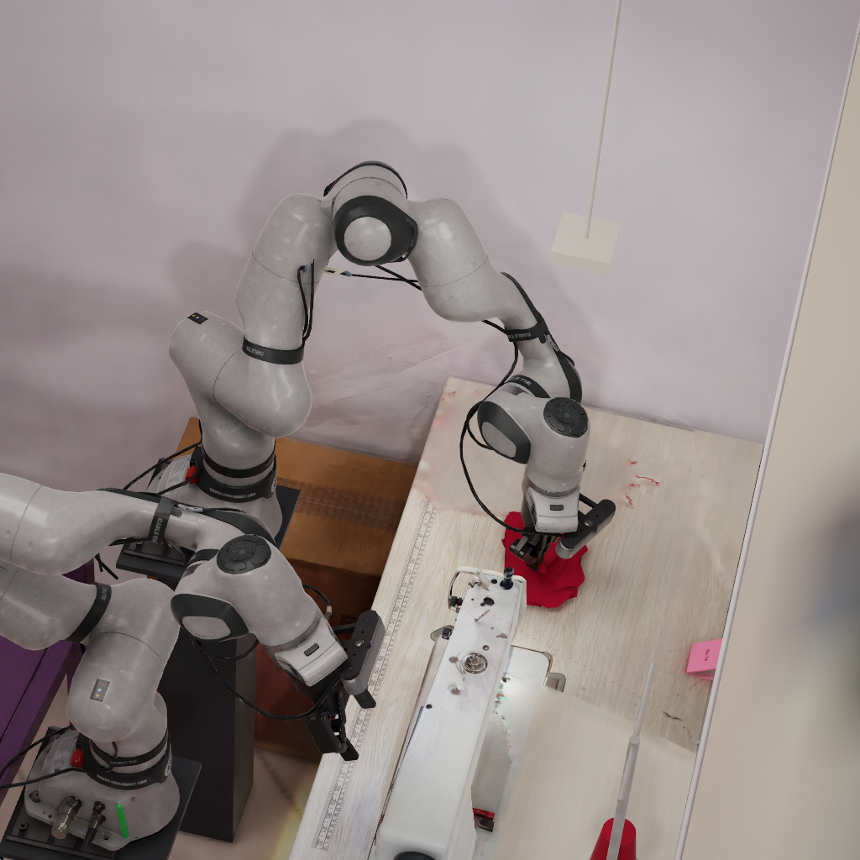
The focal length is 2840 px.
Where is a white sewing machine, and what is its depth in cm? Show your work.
Pixel: (451, 757)
Edges: (415, 706), (526, 739)
Size in the image = √((526 - 415)² + (739 - 706)²) = 116 px
Physical size ≈ 17.8 cm
Depth = focal length · physical size / size in the image = 2840 · 17.8 / 116 = 435.8 cm
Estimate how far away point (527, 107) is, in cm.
433.8
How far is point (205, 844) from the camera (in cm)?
506.7
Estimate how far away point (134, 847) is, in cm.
412.5
